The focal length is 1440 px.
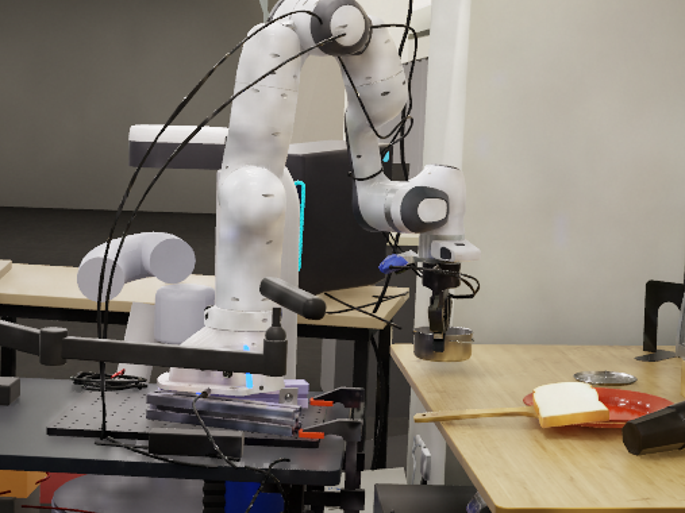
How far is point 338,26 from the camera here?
241.9 centimetres

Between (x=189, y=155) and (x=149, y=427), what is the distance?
3.064ft

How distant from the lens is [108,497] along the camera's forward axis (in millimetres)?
3415

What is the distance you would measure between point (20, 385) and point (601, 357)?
3.865 ft

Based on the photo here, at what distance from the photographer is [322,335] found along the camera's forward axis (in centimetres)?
376.9

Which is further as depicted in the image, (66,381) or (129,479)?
(129,479)

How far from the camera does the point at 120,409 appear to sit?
2554 millimetres

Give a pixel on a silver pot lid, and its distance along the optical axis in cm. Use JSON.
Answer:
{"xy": [597, 380], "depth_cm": 270.1}

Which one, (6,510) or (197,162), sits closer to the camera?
(6,510)

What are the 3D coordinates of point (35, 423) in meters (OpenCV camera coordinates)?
(-0.530, 0.289, 2.483)

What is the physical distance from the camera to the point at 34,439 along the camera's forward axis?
236.9 centimetres

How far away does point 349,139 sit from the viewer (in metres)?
2.678

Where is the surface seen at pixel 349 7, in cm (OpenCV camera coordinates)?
(1.1, -42.2, 242.8)

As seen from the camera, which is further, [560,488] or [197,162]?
[197,162]

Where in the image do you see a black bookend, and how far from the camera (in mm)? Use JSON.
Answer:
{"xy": [670, 289], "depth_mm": 2991}

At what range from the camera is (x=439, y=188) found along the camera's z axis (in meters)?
2.677

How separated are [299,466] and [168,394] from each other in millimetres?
331

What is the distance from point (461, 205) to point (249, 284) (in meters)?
0.477

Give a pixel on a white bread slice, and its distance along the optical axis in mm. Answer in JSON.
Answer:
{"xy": [589, 407], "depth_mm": 2271}

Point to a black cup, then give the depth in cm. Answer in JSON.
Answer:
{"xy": [680, 417], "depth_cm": 217.2}

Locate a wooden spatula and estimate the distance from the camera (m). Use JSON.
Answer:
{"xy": [485, 413], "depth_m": 2.340}

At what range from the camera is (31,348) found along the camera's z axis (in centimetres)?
208.1
